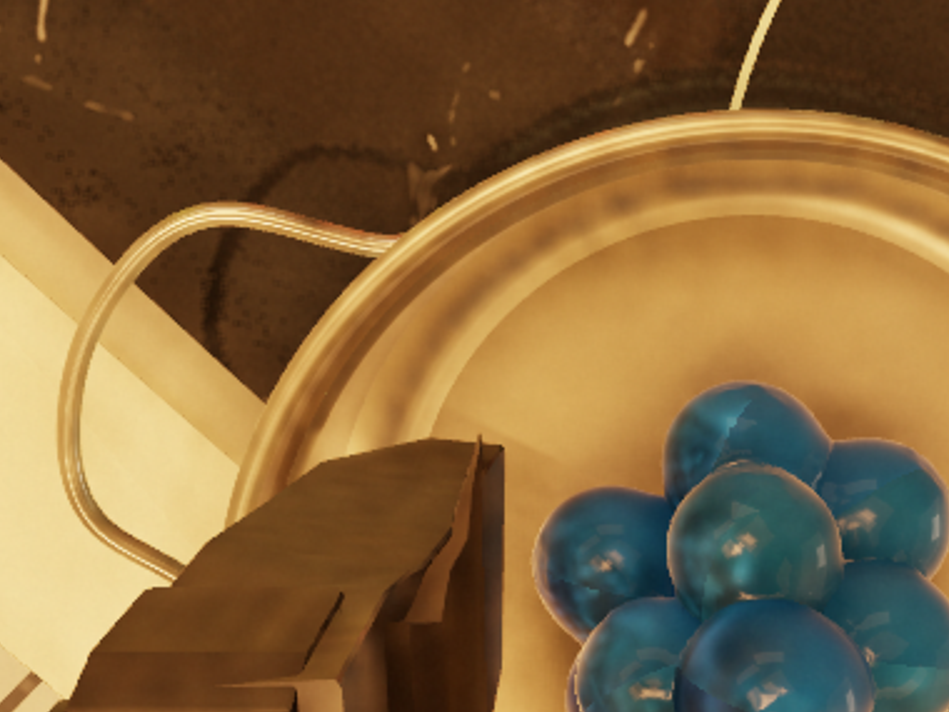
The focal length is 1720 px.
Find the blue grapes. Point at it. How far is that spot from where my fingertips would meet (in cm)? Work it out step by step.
Where the fingertips would meet: pixel (781, 590), depth ≈ 13.9 cm
Blue grapes: pixel (800, 663), depth ≈ 15.0 cm
Ahead = object depth − fingertip depth = 15.0 − 13.9 = 1.1 cm
Right of the fingertips ≈ 0.2 cm
Down from the fingertips ≈ 0.8 cm
Total distance = √(ahead² + right² + down²) = √(1.1² + 0.2² + 0.8²) = 1.4 cm
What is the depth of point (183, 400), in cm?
18.1
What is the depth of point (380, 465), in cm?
12.9
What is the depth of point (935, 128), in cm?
17.4
